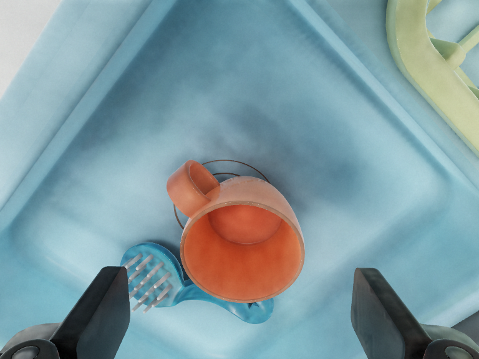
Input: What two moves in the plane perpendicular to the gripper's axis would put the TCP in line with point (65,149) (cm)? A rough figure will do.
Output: left by 9 and up by 4
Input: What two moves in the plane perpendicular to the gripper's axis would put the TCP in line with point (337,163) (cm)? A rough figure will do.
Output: right by 5 and up by 3
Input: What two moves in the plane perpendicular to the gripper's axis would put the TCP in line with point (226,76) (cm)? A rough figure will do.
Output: left by 1 and up by 7
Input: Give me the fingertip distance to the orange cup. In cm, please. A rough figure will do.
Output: 8
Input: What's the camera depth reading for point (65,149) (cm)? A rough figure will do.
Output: 18
